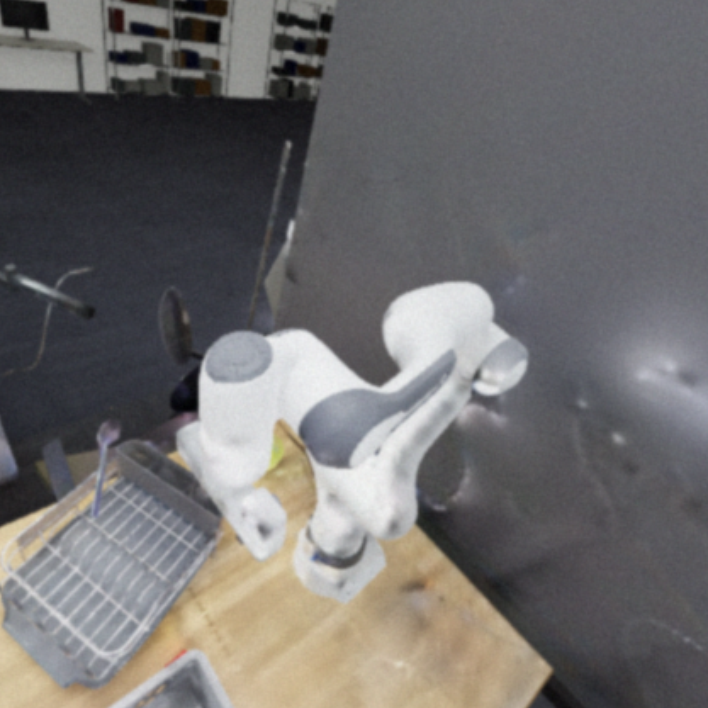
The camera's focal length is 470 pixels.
Estimate depth: the gray utensil holder at column 165, row 489. Write numbers in words.

One thousand five millimetres.

Is it the case that the spot at column 53, row 668 is closer to the camera than the spot at column 153, row 593?

Yes.

Is the spot at column 80, row 679 more in the foreground than the spot at column 165, row 508?

Yes.

